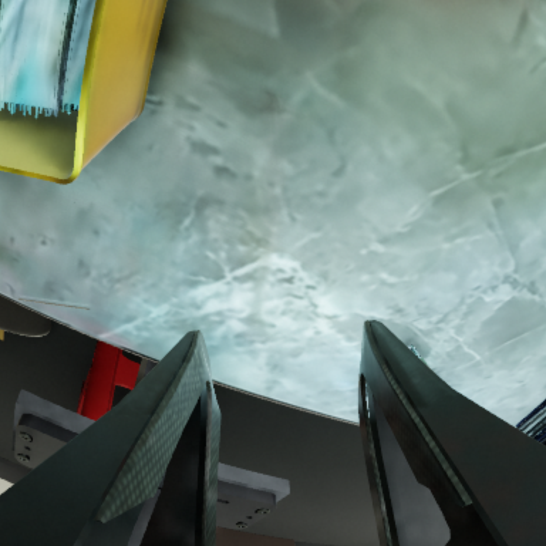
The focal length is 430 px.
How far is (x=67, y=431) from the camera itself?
9.86 inches

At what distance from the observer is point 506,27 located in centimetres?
12.5

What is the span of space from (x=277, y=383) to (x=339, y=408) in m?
0.047

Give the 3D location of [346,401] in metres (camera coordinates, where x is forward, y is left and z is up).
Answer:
(0.250, -0.044, -0.079)

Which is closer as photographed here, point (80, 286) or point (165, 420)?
point (165, 420)

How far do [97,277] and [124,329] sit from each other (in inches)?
1.33

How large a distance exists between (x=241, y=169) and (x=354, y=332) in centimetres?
10.3

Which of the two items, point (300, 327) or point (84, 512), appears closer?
point (84, 512)

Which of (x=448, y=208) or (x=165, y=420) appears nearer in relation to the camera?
(x=165, y=420)

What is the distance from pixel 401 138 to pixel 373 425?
11.3cm

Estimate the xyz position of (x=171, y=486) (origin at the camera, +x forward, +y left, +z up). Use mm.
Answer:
(82, 23, -46)

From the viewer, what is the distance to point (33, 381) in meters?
1.449

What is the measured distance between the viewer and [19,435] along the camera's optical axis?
0.244 m

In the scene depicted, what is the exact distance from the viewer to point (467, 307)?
0.678ft

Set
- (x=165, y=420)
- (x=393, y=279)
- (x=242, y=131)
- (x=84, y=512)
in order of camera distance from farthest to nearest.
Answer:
(x=393, y=279) → (x=242, y=131) → (x=165, y=420) → (x=84, y=512)

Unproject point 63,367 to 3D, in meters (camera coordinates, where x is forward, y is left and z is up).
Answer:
(1.390, 0.762, -0.342)

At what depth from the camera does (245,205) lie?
0.569 feet

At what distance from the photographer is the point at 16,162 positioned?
0.101 meters

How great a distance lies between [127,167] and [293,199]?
70mm

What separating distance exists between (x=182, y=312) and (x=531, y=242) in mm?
177

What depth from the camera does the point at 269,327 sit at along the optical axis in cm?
21.3

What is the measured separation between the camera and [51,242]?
7.22 inches

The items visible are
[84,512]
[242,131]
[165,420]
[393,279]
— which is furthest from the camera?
[393,279]
